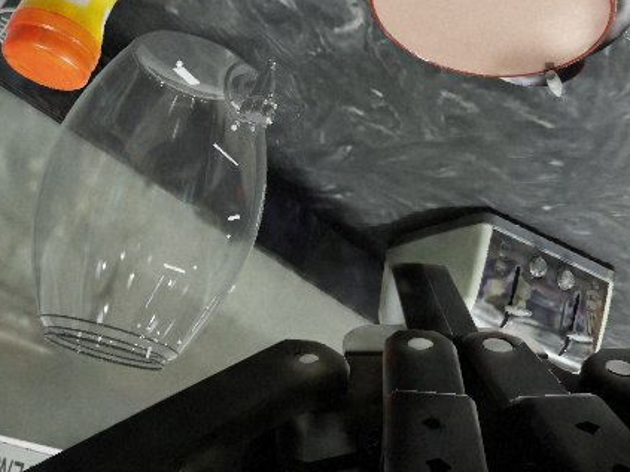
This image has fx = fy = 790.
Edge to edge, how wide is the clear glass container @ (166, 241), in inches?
about 9.1 in
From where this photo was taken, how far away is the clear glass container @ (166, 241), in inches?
about 30.1 in
